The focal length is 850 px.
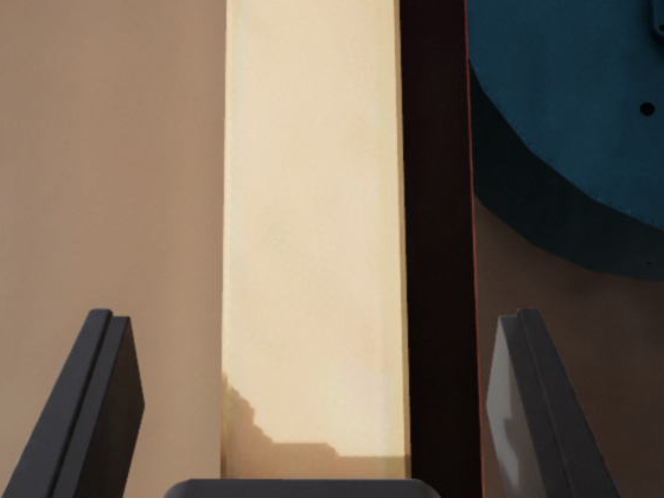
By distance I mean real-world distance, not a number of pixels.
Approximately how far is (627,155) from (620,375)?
1.168 ft

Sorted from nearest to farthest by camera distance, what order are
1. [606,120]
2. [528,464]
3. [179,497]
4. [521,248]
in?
[179,497]
[528,464]
[606,120]
[521,248]

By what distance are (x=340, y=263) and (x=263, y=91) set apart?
0.118 ft

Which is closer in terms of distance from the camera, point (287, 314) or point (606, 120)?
point (287, 314)

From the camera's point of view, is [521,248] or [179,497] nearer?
[179,497]

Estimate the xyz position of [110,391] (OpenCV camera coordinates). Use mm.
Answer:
(-35, 23, 135)

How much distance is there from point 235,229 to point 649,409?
964 millimetres

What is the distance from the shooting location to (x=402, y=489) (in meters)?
0.070

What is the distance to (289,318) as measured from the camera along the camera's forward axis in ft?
0.503

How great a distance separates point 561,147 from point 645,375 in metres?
0.390

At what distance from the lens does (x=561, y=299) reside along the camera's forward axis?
40.80 inches

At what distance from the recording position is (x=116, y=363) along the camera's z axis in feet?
0.455

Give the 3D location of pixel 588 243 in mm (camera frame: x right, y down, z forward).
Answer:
(265, -6, 883)

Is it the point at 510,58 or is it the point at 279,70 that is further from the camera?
the point at 510,58

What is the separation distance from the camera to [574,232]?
0.871 m

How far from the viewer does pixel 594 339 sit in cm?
102.8

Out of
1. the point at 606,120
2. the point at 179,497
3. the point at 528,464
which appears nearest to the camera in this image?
the point at 179,497

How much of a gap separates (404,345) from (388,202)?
26 mm

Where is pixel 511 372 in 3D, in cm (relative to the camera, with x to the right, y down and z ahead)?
(2.9, 2.0, 13.8)

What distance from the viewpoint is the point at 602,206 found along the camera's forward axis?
76.4 centimetres

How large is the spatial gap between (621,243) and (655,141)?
0.375 feet

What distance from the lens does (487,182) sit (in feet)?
3.020

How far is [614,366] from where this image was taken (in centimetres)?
102.3
